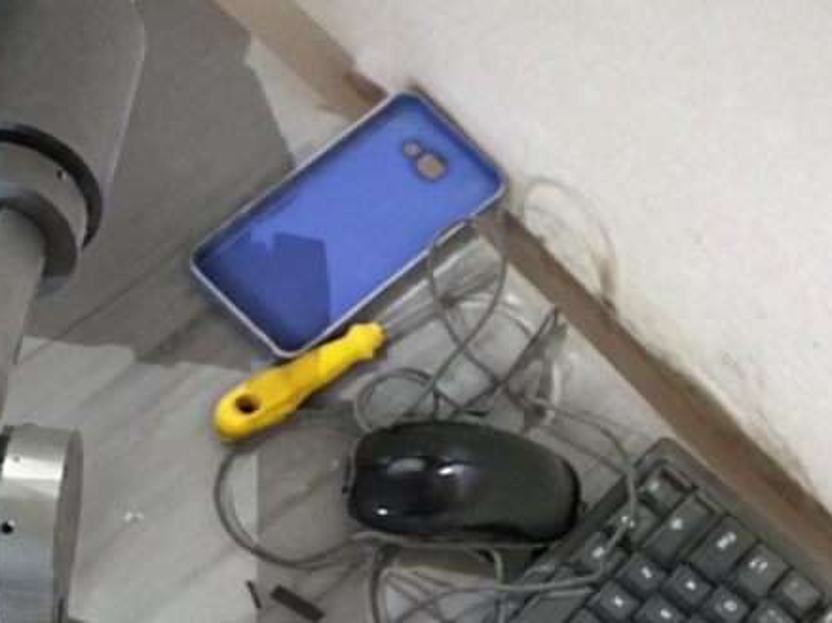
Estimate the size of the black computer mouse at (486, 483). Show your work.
Actual span ≈ 10.1 cm
Endpoints: (351, 470), (582, 493)
Span in pixels = √((582 − 351)² + (493 − 470)²) = 232 px
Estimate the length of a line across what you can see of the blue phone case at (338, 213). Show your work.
Actual span ≈ 7.4 cm
Endpoints: (300, 165), (395, 284)
Span in pixels = √((395 − 300)² + (284 − 165)²) = 152 px
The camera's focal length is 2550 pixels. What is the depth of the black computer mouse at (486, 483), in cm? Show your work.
Distance from the camera = focal length × actual span ÷ span in pixels = 2550 × 10.1 ÷ 232 = 111.0 cm
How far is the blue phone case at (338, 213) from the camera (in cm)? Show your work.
Distance from the camera = focal length × actual span ÷ span in pixels = 2550 × 7.4 ÷ 152 = 124.1 cm
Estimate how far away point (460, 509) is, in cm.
109.4
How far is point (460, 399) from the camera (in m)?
1.150
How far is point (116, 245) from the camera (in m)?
1.150
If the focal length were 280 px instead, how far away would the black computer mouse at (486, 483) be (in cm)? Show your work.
Distance from the camera = focal length × actual span ÷ span in pixels = 280 × 10.1 ÷ 232 = 12.2 cm
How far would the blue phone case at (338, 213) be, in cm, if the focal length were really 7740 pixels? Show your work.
Distance from the camera = focal length × actual span ÷ span in pixels = 7740 × 7.4 ÷ 152 = 376.8 cm
